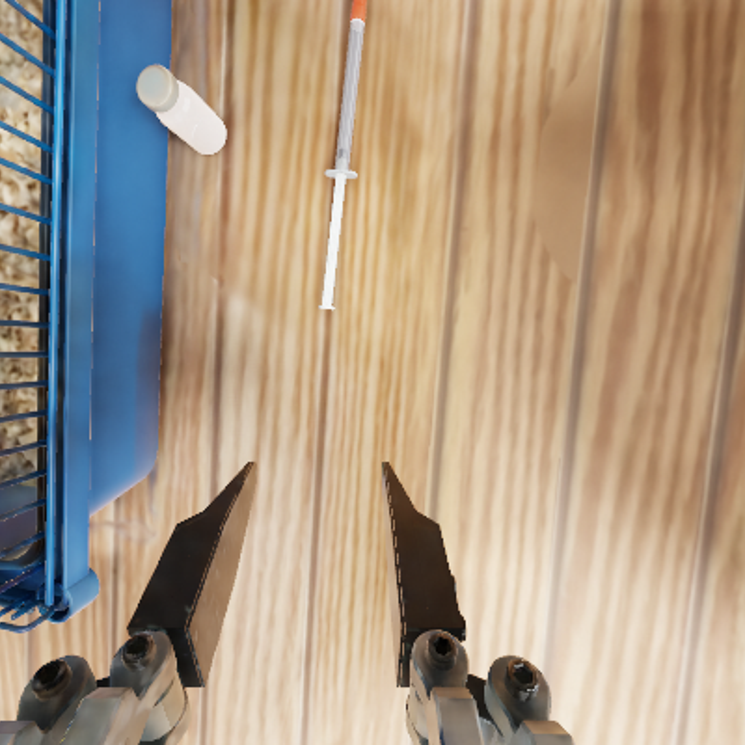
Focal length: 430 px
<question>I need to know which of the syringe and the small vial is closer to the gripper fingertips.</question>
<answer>The syringe</answer>
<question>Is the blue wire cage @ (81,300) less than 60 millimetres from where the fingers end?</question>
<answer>No</answer>
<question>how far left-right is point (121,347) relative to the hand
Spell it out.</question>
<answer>Left: one hundred fifteen millimetres</answer>
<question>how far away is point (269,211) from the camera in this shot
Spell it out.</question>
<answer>Two hundred fifty-four millimetres</answer>
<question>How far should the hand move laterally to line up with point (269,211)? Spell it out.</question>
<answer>Left: thirty-nine millimetres</answer>
